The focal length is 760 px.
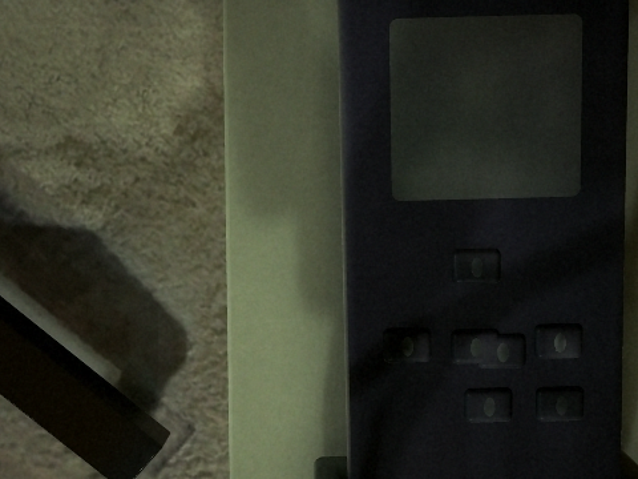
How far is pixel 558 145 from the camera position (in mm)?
131

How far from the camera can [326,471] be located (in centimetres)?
14.7

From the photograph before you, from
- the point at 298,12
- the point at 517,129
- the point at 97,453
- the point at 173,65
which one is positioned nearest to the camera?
the point at 517,129

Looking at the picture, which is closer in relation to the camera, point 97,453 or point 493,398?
point 493,398

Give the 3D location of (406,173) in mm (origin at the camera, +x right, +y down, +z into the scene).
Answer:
(15, -11, 133)

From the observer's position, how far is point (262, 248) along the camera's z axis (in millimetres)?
158

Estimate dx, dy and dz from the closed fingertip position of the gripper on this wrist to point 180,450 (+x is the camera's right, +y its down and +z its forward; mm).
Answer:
(-200, 203, 774)

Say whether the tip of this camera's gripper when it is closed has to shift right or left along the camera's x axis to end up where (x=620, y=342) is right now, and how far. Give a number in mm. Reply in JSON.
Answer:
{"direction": "right", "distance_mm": 23}

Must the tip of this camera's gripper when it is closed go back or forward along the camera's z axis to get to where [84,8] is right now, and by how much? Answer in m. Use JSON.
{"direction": "forward", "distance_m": 0.718}

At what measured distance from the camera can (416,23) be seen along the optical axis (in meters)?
0.130

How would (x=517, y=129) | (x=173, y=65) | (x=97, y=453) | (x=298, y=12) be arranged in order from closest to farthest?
1. (x=517, y=129)
2. (x=298, y=12)
3. (x=97, y=453)
4. (x=173, y=65)

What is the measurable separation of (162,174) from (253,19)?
2.513 feet

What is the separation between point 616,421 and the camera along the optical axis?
0.448 feet

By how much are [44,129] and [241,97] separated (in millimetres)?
805

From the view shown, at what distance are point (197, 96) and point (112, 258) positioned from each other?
0.216 meters

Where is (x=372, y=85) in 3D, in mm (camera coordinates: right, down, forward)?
(9, -27, 131)

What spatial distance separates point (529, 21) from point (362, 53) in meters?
0.029

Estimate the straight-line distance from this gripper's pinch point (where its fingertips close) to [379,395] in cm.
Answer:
4.0

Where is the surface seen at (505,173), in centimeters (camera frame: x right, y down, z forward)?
(3.3, -1.1, 13.2)

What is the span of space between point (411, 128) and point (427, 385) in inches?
1.81

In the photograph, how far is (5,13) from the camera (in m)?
0.881

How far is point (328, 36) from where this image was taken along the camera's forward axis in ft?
0.501

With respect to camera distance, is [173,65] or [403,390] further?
[173,65]

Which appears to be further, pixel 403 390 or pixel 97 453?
pixel 97 453

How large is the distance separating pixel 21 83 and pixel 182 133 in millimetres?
192

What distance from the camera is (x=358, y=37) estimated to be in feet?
0.428

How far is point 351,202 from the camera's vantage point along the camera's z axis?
13.4cm
